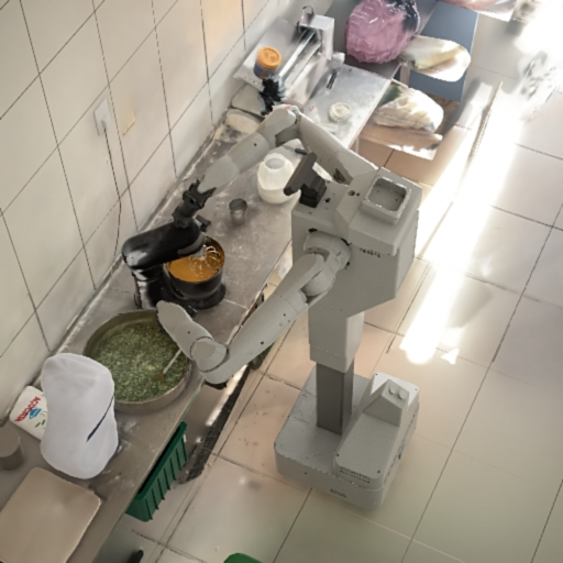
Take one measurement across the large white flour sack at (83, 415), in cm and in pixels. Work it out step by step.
Actual size ~ 23.8 cm
Opposite edges: (47, 415), (114, 416)
Size in pixels = sqrt((114 - 47)**2 + (416 - 415)**2) = 67 px
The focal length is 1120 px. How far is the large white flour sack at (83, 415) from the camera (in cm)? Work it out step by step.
Depth = focal length * actual size / size in pixels = 1120 * 23.8 / 67 = 397.9 cm
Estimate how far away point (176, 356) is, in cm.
416.2
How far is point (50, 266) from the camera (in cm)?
399.6
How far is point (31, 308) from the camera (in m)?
3.98
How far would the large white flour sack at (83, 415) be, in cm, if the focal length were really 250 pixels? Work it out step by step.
Depth = focal length * actual size / size in pixels = 250 * 23.8 / 67 = 88.8 cm
